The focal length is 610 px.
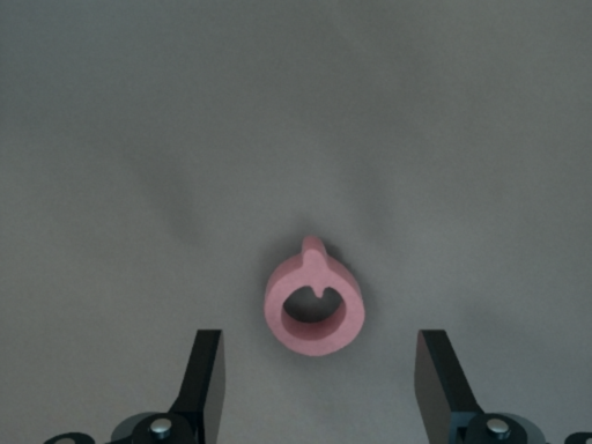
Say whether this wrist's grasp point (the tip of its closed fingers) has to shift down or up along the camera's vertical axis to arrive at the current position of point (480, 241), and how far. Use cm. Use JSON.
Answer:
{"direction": "up", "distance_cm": 3.1}

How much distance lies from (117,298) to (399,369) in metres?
0.104

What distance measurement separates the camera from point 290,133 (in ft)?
0.624

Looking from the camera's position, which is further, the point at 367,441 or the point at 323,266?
the point at 367,441

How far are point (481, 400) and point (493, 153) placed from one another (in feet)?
0.310

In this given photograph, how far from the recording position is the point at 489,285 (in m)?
0.209

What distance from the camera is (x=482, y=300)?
0.211 metres

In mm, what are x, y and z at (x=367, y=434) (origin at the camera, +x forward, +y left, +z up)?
(231, -27, -81)

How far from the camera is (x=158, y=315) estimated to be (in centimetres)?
21.3

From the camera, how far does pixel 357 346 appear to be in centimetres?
21.7

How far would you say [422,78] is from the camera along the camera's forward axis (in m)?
0.184

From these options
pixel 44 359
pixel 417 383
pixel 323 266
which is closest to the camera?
pixel 417 383

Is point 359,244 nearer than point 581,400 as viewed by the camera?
Yes

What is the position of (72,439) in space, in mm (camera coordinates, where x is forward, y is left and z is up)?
(122, 45, -44)

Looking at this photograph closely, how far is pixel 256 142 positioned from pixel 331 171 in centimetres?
2.6

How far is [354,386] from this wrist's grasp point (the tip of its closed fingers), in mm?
54

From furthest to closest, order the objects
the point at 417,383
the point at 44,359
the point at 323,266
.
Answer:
the point at 44,359 > the point at 323,266 > the point at 417,383

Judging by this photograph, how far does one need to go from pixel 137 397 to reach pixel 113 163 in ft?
0.293

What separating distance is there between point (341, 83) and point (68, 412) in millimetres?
156

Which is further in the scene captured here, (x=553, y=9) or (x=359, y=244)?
(x=359, y=244)

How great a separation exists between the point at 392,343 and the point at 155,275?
0.087 meters

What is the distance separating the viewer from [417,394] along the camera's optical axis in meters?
0.172

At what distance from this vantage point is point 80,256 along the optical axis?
0.205 m

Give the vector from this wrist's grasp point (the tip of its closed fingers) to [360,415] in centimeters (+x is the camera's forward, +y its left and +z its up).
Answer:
(5.1, -1.7, -3.5)

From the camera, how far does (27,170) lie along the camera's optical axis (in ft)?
0.638

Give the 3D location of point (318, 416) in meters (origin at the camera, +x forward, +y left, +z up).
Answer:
(0.228, -0.008, -0.073)

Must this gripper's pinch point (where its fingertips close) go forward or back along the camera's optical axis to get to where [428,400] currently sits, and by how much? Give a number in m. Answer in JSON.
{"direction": "back", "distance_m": 0.019}
